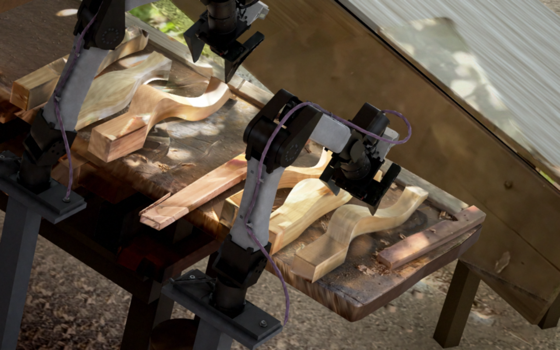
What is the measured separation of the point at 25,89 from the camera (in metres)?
4.515

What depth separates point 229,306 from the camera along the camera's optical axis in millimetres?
4053

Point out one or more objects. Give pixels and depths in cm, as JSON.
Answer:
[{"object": "large leg blank", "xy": [149, 101], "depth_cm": 452.7}, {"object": "wooden strip", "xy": [451, 232], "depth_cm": 447.5}, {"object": "light wood curved leg", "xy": [329, 243], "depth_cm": 428.8}, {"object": "reddish wooden plank", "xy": [154, 219], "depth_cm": 427.4}]

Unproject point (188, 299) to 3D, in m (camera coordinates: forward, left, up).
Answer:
(4.083, 0.175, -0.237)

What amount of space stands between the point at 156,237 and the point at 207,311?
55.3 cm

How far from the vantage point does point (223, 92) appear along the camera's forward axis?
15.418 ft

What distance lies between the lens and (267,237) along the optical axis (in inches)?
158.07

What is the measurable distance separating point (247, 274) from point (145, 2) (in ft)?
1.857

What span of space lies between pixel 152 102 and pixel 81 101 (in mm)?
350

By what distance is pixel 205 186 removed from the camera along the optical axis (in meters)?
4.411

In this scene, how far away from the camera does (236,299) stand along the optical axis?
4.046 meters

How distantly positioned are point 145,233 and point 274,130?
793mm

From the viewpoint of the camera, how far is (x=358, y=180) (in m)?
4.239

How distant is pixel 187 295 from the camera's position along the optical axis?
13.420 ft

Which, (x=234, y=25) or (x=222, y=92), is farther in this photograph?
(x=222, y=92)

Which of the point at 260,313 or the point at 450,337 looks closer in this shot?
the point at 260,313

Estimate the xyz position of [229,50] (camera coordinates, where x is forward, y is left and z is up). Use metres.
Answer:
(4.292, 0.102, 0.250)

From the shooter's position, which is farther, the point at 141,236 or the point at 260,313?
the point at 141,236
